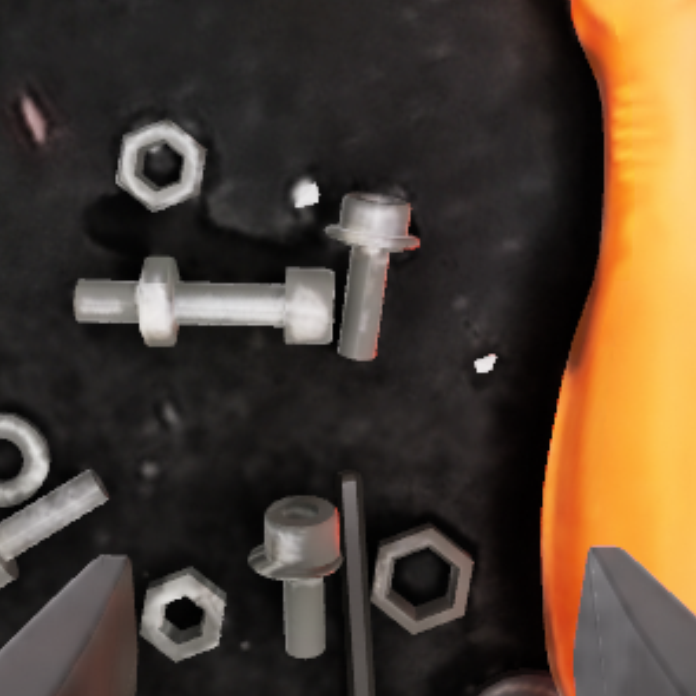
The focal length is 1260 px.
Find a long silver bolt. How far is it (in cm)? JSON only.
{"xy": [232, 303], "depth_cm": 16.0}
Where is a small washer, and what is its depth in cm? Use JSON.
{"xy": [27, 480], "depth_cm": 16.6}
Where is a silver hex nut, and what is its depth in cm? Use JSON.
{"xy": [194, 161], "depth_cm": 16.1}
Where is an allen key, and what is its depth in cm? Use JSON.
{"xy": [359, 591], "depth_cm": 16.7}
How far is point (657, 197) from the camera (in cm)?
15.5
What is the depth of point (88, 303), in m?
0.160
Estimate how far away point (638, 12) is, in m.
0.151
